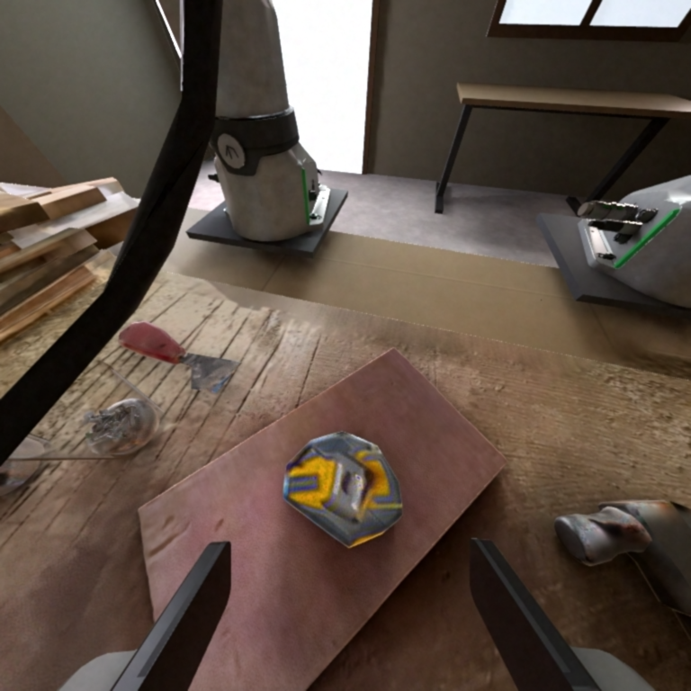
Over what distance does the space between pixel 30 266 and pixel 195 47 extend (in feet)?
1.422

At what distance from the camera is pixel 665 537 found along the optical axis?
13.9 centimetres

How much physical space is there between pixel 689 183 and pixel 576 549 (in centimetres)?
44.3

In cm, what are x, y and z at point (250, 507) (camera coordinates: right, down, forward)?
(-6.9, 11.7, 16.0)

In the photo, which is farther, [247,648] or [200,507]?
[200,507]

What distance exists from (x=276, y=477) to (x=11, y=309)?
37.4 centimetres

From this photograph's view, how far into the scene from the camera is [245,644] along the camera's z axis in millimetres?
125

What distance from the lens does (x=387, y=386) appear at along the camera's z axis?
21.5 centimetres

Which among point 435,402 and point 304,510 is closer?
point 304,510

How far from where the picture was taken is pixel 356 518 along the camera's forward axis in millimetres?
132

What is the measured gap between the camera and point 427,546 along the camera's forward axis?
0.149 metres

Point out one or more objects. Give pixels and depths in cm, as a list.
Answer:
- tape measure [330, 470]: 14.6 cm
- brown wooden batten [13, 267]: 25.9 cm
- red handled putty knife [214, 373]: 22.2 cm
- weathered board [40, 274]: 27.3 cm

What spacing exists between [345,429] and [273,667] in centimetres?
13.1

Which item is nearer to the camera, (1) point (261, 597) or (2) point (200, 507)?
(1) point (261, 597)

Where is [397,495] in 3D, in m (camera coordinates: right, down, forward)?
(0.033, 0.094, 0.140)

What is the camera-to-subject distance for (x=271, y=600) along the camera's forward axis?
0.135 metres

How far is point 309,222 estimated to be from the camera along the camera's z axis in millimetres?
371

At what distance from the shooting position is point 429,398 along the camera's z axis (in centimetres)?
20.9
